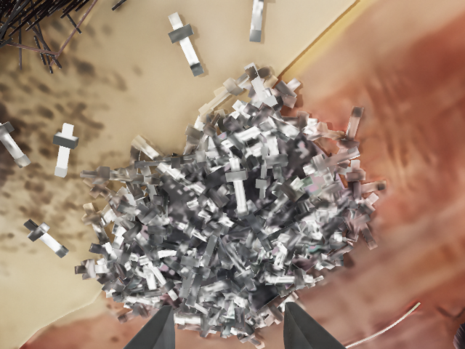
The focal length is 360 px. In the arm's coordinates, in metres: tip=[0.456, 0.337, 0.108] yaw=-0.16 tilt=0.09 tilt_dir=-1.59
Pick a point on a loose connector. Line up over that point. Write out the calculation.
Loose connector: at (258, 31)
Spot straight below the gripper: (226, 257)
Offset right in the image ≈ 0.011 m
Offset up in the image ≈ 0.080 m
Image right, in the arm's axes = (cos(yaw), sin(yaw)) = (cos(-0.16), sin(-0.16)) = (0.987, -0.159)
Image up, in the arm's axes = (-sin(yaw), cos(yaw)) = (0.159, 0.987)
Move = offset right × image right + offset up × image up = 0.011 × (0.987, -0.159) + 0.080 × (0.159, 0.987) = (0.024, 0.077) m
Target = tip + move = (0.456, 0.337) + (0.024, 0.077) = (0.480, 0.414) m
Length of the move = √(0.024² + 0.077²) = 0.081 m
Lined up before moving (within 0.02 m)? 0.081 ≥ 0.02, so no
